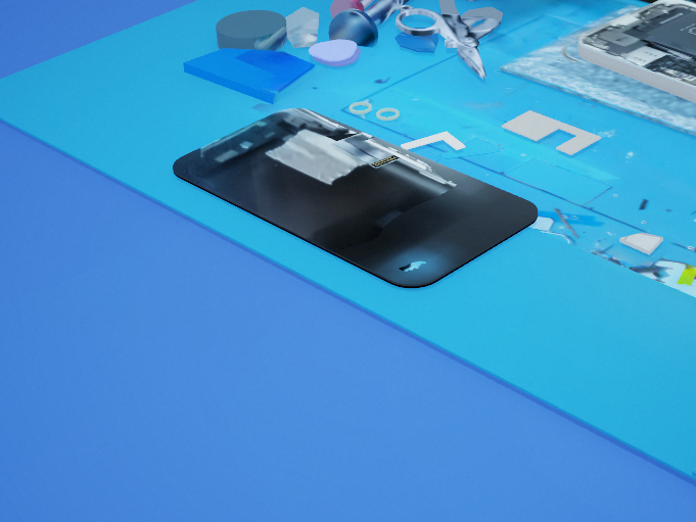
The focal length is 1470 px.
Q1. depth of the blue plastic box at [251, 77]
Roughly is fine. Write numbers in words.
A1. sixty-seven centimetres

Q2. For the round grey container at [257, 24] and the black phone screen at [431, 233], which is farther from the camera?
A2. the round grey container

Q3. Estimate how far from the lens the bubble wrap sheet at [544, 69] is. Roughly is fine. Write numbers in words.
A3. sixty-six centimetres

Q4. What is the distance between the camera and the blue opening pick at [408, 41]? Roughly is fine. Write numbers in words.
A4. seventy centimetres

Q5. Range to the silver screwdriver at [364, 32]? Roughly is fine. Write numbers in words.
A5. seventy centimetres

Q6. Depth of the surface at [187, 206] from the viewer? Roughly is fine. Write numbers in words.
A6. fifty-eight centimetres

